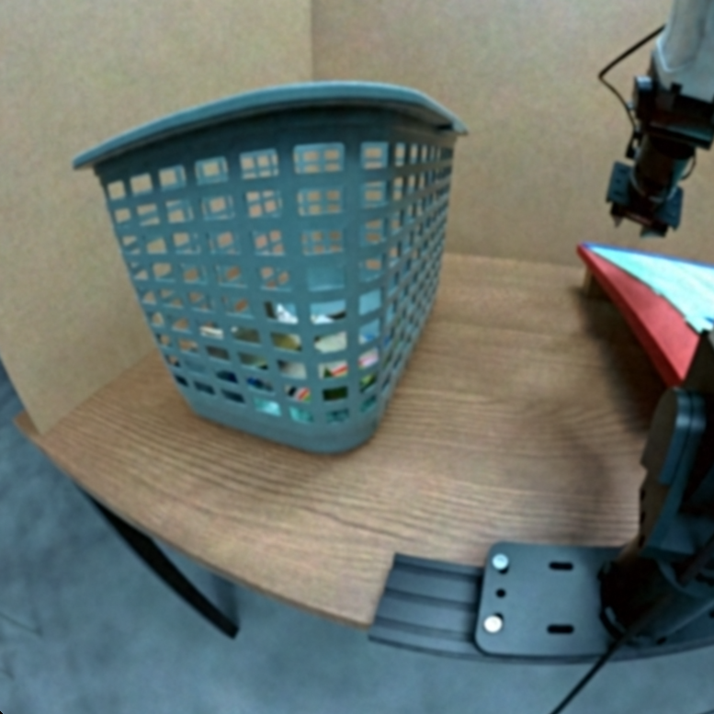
Between the grey plastic basket seen at (159, 148) and the surface at (109, 342), the nearer to the camera turns out to be the grey plastic basket seen at (159, 148).
The distance from the camera to the shirt seen at (699, 282) comes out to 40.2 centimetres.
The surface at (306, 131) lies at roughly 15.5 centimetres from the camera.
The 3D distance between the board seen at (604, 282) and the surface at (112, 637) comes to 139.3 centimetres.
The camera is separated from the board seen at (604, 282) by 43.9 centimetres.
In the real scene, the surface at (109, 342) and the shirt seen at (699, 282) are separated by 90.0 centimetres, point to point.
